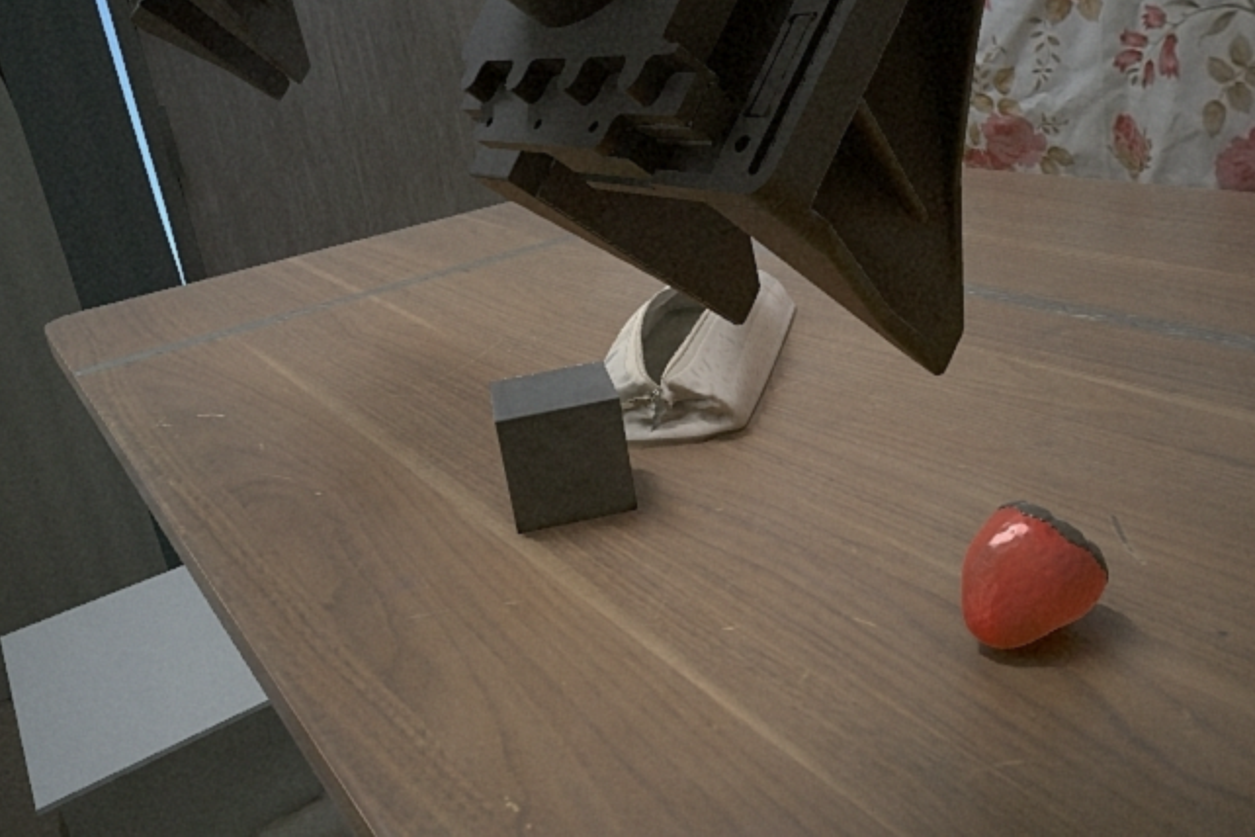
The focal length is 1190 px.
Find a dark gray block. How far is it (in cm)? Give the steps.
Location: (562, 431)
Opposite edges: (502, 458), (625, 433)
Size in pixels = √((625 − 502)² + (458 − 433)²) = 126 px
True size ≈ 5.2 cm
Distance from the camera = focal length × true size / size in pixels = 1190 × 5.2 / 126 = 49.1 cm
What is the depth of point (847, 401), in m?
0.592
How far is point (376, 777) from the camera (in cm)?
36.6
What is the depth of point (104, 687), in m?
1.563
